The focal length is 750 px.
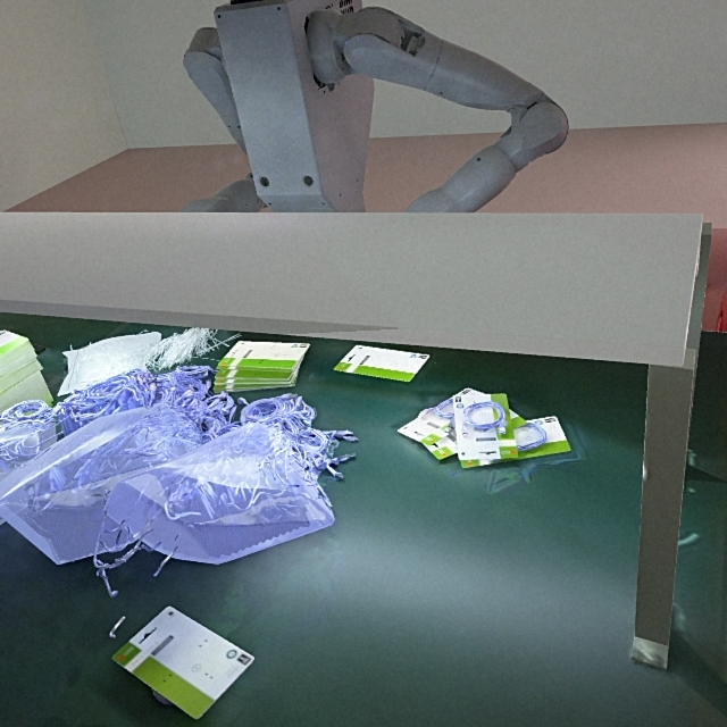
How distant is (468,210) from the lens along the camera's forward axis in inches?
66.79

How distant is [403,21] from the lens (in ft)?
5.318

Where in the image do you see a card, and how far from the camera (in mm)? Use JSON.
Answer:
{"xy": [289, 356], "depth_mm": 1643}

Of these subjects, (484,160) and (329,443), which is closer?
(329,443)

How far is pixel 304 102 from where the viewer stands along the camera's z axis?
1.646 metres

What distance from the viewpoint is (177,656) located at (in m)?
1.000

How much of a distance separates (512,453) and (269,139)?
94.3cm

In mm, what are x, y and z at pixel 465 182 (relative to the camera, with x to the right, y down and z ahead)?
(227, -405, 1674)

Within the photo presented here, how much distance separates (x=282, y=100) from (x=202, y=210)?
35.2 centimetres

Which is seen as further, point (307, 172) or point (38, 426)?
point (307, 172)

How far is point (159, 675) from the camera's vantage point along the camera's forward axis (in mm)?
979

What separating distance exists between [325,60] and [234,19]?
209 mm

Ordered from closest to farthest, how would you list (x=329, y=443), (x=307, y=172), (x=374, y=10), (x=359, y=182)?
1. (x=329, y=443)
2. (x=374, y=10)
3. (x=307, y=172)
4. (x=359, y=182)

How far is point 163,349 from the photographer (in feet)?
5.844

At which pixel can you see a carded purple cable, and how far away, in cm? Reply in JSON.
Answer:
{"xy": [502, 437], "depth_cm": 128.8}

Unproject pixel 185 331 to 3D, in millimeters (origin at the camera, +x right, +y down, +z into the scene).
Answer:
(-439, -80, 1847)

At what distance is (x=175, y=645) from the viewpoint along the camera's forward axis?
101.6 centimetres

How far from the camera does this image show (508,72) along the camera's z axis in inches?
65.41

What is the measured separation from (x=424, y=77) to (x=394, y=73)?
66mm
